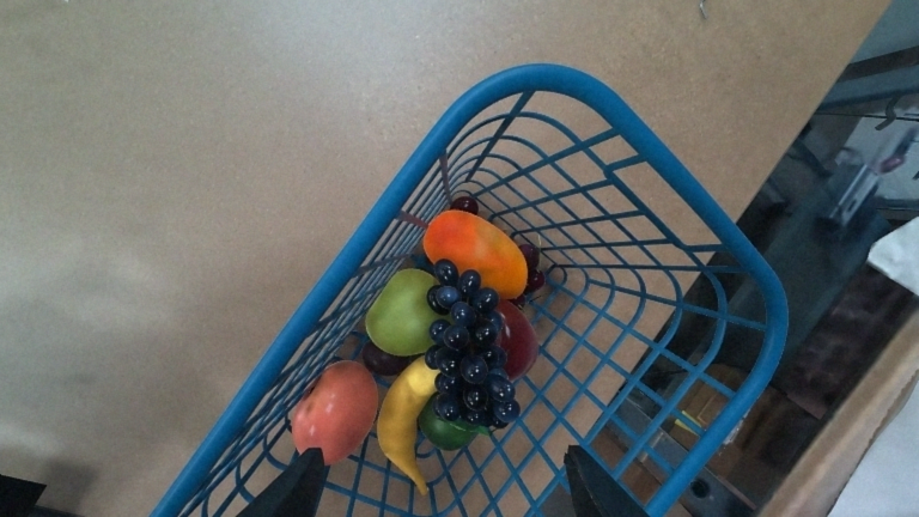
**Would the gripper have to move left or right to meet the pink red fruit seen at (339,427)?**
Left.

**What is the full left/right, up/down, forward/back move of the jaws toward the blue plastic basket seen at (364,241)? Measure in mm.**
33 millimetres to the left / 67 millimetres up / 35 millimetres forward.

**Would you say the yellow banana seen at (401,439) is less than 400 millimetres from the gripper's fingertips?**
Yes.

**Would the gripper still be short of the pink red fruit seen at (339,427) after advancing 80 millimetres in the direction it points?**
Yes.

**How much farther forward along the gripper's axis is the black grapes seen at (473,389) than the fingertips? Measure in mm.**
96 millimetres.

**Give the straight-line distance between the spot at pixel (304,22) and the tool tip. Measure in mm.**
310 millimetres.

